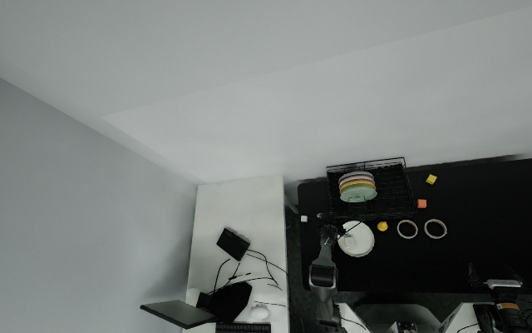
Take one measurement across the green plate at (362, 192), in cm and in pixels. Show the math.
Real size ≈ 18.3 cm
Edge pixels: (340, 194), (376, 194)
Size in pixels = 376 - 340 = 36 px
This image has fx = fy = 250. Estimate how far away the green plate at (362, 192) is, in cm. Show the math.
Distance from the camera = focal length · real size / size in pixels = 250 · 18.3 / 36 = 127.1 cm
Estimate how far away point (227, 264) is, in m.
1.416
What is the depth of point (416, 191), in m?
1.336
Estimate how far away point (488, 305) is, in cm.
96.0
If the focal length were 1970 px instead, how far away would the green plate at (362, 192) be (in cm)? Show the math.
Distance from the camera = focal length · real size / size in pixels = 1970 · 18.3 / 36 = 1001.4 cm
